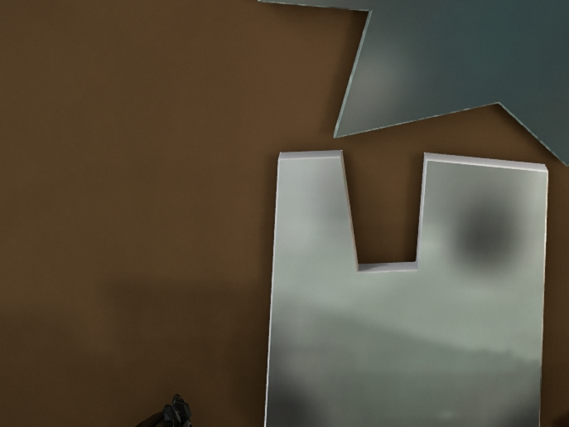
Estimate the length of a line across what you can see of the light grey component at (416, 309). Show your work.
Real size: about 5.0 cm
Edges: (270, 305), (543, 314)
Size in pixels = sqrt((543 - 270)^2 + (314 - 305)^2) = 273 px
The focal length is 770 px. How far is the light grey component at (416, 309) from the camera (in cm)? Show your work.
Depth = focal length * real size / size in pixels = 770 * 5.0 / 273 = 14.1 cm
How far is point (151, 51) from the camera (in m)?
0.125
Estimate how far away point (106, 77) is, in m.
0.126
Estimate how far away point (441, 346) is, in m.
0.144
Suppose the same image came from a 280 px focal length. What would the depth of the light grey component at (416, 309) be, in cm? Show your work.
Depth = focal length * real size / size in pixels = 280 * 5.0 / 273 = 5.1 cm
